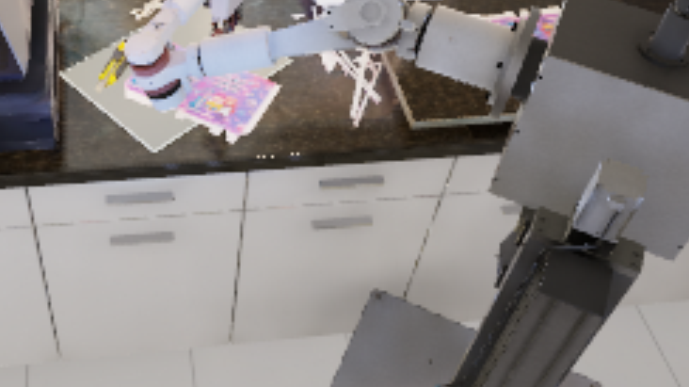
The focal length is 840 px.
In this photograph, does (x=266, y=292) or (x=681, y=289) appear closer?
(x=266, y=292)

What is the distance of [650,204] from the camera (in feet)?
3.988

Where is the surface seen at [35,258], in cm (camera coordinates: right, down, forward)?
(-67.9, 14.6, 178.6)

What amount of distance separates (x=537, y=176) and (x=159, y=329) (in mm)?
1205

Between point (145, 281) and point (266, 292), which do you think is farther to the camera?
point (266, 292)

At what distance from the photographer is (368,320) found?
2.057 m

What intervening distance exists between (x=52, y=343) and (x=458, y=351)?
99.8cm

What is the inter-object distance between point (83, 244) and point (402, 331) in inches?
30.73

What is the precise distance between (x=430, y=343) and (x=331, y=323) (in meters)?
0.331

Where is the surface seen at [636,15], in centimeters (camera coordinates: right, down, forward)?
(38.9, -24.1, 118.3)

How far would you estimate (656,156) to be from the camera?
1.155 meters

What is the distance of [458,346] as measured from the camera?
2.055 meters

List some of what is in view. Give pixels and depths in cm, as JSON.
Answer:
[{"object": "grey cutting board", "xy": [111, 97], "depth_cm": 168.2}]

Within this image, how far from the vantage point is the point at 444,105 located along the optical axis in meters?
1.756

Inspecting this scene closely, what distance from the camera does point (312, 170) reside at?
1.764 metres

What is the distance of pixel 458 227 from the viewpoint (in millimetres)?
2049

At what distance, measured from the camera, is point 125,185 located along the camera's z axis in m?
1.665

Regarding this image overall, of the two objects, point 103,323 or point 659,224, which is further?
point 103,323
